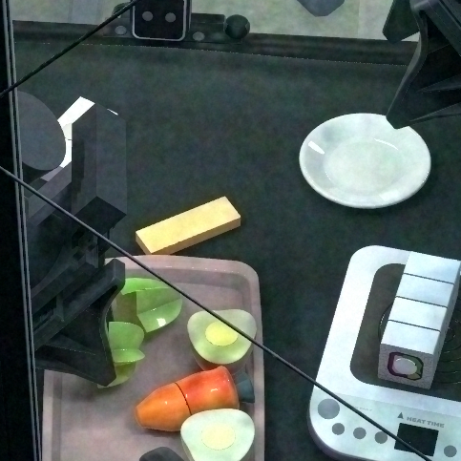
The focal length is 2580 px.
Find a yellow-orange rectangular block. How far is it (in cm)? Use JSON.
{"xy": [219, 219], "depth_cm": 189.3}
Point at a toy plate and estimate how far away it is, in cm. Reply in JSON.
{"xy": [344, 165], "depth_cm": 194.1}
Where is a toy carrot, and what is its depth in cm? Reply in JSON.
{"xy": [225, 391], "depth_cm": 174.3}
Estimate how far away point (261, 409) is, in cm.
176.3
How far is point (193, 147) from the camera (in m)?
1.959
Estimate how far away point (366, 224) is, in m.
1.903
